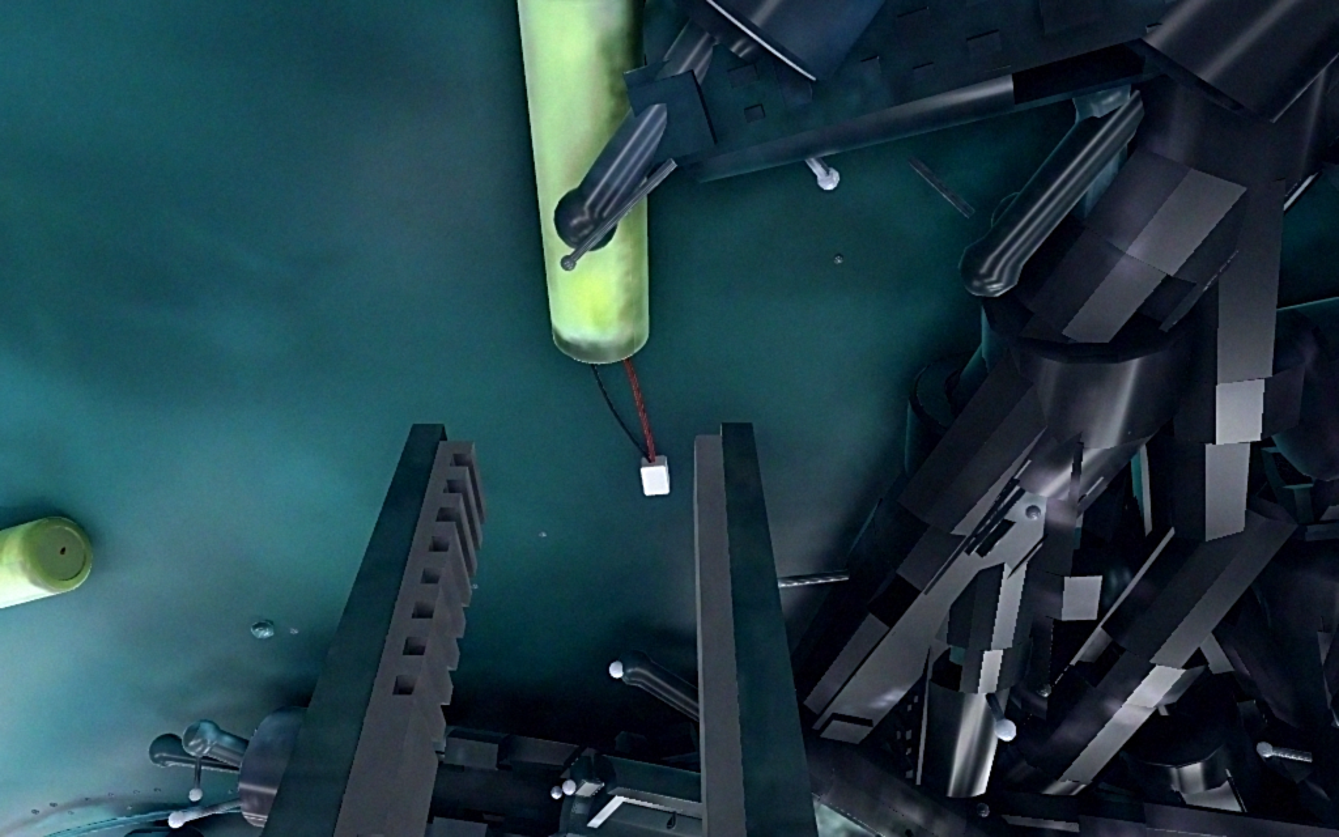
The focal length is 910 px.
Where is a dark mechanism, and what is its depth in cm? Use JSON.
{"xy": [957, 731], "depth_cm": 17.2}
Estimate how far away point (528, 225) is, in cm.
13.3
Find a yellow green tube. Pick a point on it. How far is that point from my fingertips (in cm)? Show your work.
Where the fingertips would meet: pixel (585, 467), depth ~ 10.8 cm
Yellow green tube: pixel (29, 557), depth ~ 16.5 cm
Ahead = object depth - fingertip depth = 16.5 - 10.8 = 5.7 cm
Right of the fingertips ~ -10.6 cm
Down from the fingertips ~ 1.9 cm
Distance = sqrt(ahead**2 + right**2 + down**2) = sqrt(5.7**2 + (-10.6)**2 + 1.9**2) = 12.2 cm
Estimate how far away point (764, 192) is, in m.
0.130
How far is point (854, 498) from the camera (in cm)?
17.3
